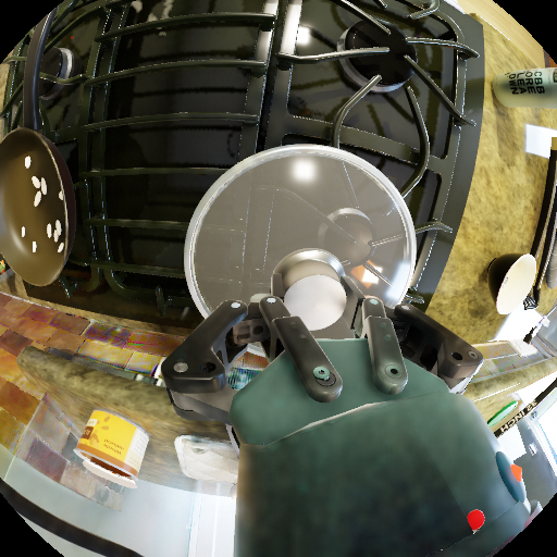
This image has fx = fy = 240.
Q1. I need to point straight at the black stove at x=101, y=95. How much left/right, how much up/down in metres? Format: JSON Use signs: + is right and up.
A1. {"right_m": -0.220, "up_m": 0.198}

Q2. How far do the arm's fingertips sit from the black bowl at x=504, y=267 in metres? Format: JSON
A2. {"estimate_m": 0.346}

Q3. Straight-line distance, gripper fingertips to the dark frying pan at x=20, y=205 in metres? Format: JSON
A3. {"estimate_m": 0.398}

Q4. How far away along the pointing direction is the black stove at x=101, y=95 from the gripper fingertips in metres? Format: JSON
A4. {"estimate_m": 0.086}

